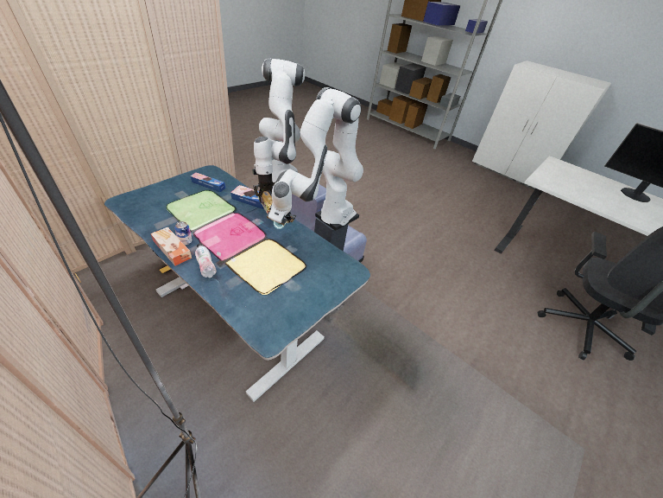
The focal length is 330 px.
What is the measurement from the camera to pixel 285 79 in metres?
1.59

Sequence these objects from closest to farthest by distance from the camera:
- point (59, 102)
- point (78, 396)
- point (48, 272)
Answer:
point (78, 396), point (48, 272), point (59, 102)

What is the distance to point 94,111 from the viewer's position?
1.83m

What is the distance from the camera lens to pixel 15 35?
146.4cm

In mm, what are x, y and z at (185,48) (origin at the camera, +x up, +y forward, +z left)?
(1228, 2007, 899)

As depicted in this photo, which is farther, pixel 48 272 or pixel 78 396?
pixel 48 272

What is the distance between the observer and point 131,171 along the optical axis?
216.2 cm

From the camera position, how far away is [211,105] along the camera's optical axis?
2.34 meters

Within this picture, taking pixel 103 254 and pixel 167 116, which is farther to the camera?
pixel 103 254

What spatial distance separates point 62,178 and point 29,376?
151.8 centimetres

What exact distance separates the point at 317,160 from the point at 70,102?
1.42m

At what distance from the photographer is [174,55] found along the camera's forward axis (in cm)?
197.7

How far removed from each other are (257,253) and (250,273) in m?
0.14

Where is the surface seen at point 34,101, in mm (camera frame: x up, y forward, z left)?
(738, 1637, 1486)

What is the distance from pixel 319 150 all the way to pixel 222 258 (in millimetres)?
701

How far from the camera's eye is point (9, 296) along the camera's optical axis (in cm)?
101.0

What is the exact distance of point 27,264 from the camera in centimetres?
127.5
